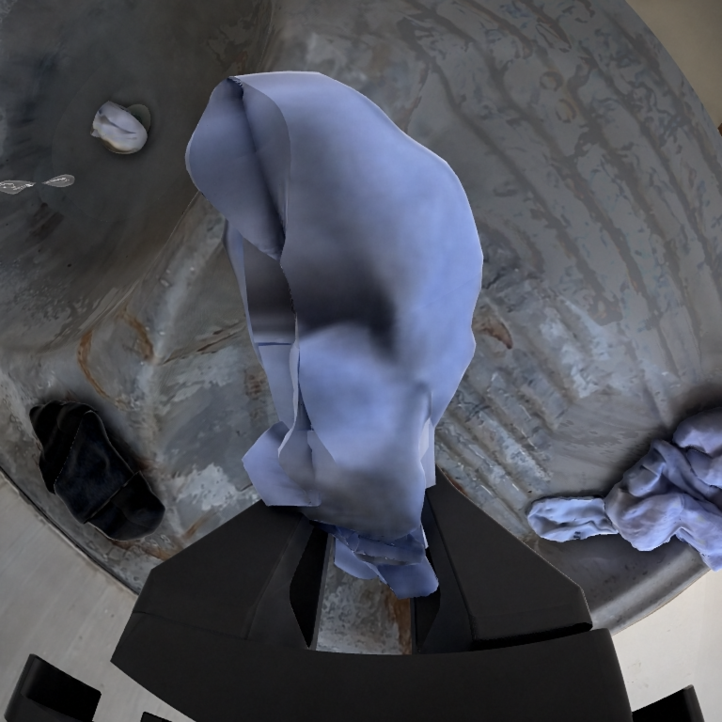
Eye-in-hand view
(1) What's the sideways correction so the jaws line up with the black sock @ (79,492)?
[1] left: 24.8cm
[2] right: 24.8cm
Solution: [1] left: 24.8cm
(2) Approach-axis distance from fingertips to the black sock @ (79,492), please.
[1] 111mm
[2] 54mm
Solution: [2] 54mm
